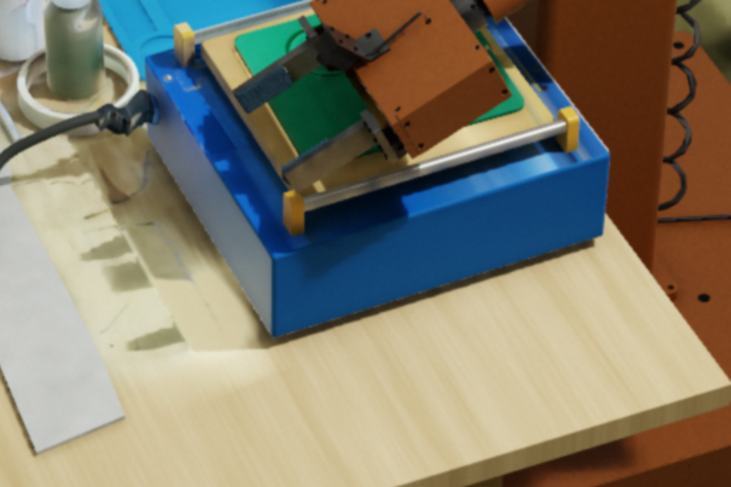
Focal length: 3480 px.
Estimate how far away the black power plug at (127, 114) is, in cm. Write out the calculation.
Real size ~ 5.1 cm
Edges: (97, 126), (157, 103)
Size in pixels = sqrt((157 - 97)**2 + (126 - 103)**2) = 64 px
Depth = focal length * real size / size in pixels = 3480 * 5.1 / 64 = 277.3 cm
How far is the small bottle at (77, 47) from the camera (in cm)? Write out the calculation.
Real size ~ 4.8 cm
Edges: (45, 49), (103, 46)
Size in pixels = sqrt((103 - 45)**2 + (49 - 46)**2) = 58 px
Depth = focal length * real size / size in pixels = 3480 * 4.8 / 58 = 288.0 cm
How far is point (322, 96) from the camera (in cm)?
269.4
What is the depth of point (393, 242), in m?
2.640
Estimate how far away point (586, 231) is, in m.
2.722
